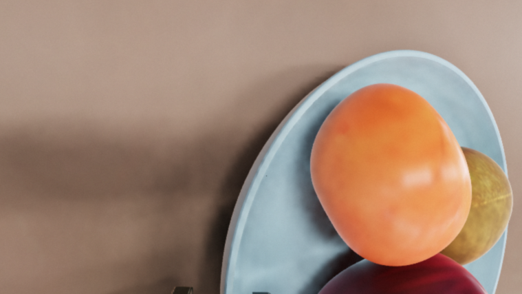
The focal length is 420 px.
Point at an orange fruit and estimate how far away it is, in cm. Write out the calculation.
Position in the image: (404, 150)
Edges: (345, 97), (436, 254)
Apparent size = sqrt((436 - 345)^2 + (254 - 97)^2) = 181 px
Actual size: about 6.9 cm
Depth = focal length * actual size / apparent size = 420 * 6.9 / 181 = 16.0 cm
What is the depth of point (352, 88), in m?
0.201
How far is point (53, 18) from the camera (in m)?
0.137
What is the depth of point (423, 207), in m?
0.145
